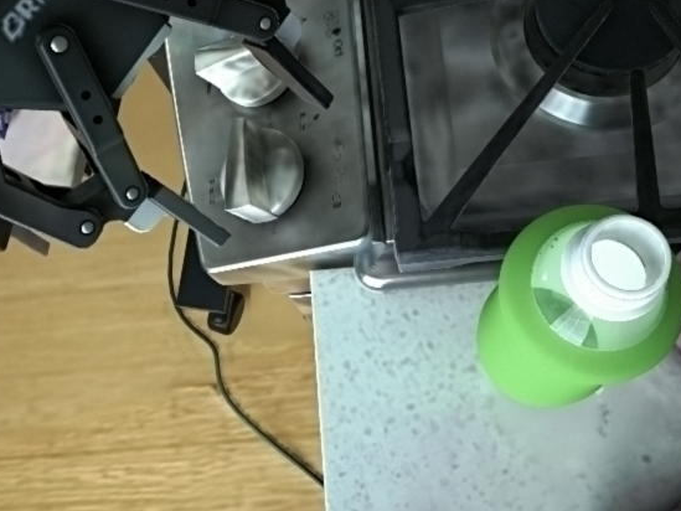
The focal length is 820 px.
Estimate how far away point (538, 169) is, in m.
0.496
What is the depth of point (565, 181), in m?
0.492
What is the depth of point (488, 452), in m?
0.422
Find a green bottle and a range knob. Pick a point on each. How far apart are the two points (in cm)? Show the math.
Green bottle: at (546, 326), depth ~ 28.1 cm
Range knob: at (272, 179), depth ~ 44.7 cm
Offset in the image plane ~ 11.6 cm
Depth offset = 44.7 - 28.1 = 16.6 cm
Total distance = sqrt(offset in the image plane**2 + depth offset**2) = sqrt(11.6**2 + 16.6**2) = 20.3 cm
